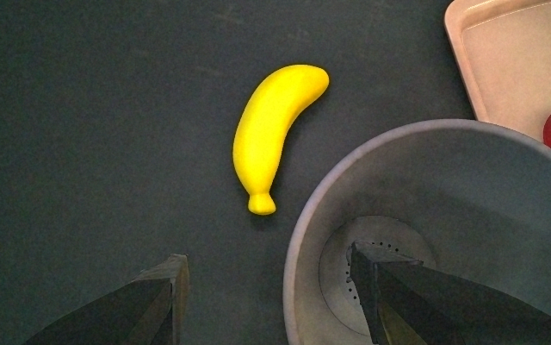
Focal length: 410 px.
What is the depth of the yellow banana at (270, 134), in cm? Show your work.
Actual span ≈ 7.9 cm
Endpoints: (247, 190), (300, 64)
Span in pixels = √((300 − 247)² + (190 − 64)²) = 137 px
Depth = focal length × actual span ÷ span in pixels = 410 × 7.9 ÷ 137 = 23.6 cm
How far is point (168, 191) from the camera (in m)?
0.252
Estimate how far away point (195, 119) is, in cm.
26.1
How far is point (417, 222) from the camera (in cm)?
24.4
